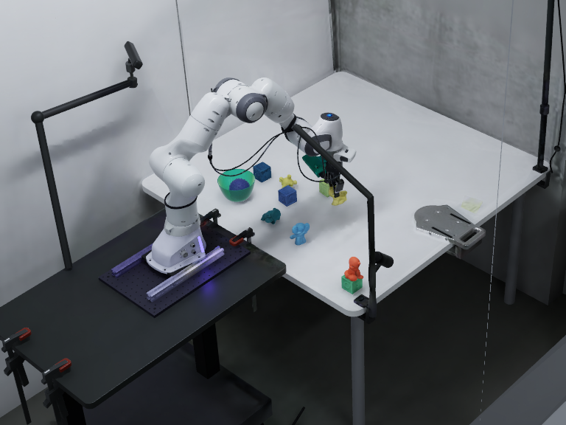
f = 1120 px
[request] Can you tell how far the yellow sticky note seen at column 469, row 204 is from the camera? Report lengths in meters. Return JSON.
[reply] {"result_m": 4.38}
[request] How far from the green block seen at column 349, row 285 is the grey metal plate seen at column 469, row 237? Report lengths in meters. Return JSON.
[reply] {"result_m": 0.55}
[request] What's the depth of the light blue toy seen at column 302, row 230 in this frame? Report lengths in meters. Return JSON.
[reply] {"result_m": 4.19}
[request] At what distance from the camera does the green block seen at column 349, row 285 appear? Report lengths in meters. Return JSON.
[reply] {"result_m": 3.98}
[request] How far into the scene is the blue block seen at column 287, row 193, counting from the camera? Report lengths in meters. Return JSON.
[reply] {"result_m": 4.41}
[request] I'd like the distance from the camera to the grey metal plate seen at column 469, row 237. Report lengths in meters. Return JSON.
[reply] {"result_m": 4.21}
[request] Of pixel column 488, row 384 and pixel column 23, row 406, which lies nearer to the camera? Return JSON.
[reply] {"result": "pixel column 23, row 406"}
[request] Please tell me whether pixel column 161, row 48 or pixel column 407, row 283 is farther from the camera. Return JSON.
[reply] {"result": "pixel column 407, row 283"}
